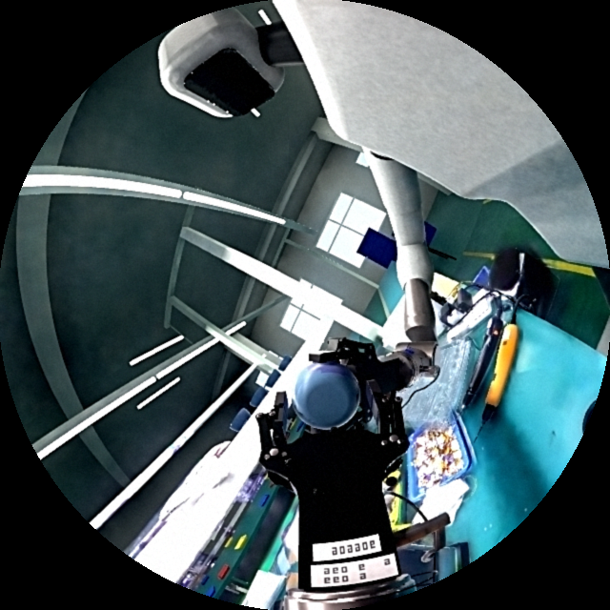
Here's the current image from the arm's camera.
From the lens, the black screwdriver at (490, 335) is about 36.3 cm away.
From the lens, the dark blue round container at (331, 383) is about 15.0 cm away.
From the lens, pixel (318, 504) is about 7.0 cm away.
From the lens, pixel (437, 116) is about 8.6 cm away.
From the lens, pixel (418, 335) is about 38.1 cm away.
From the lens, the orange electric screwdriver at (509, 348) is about 28.7 cm away.
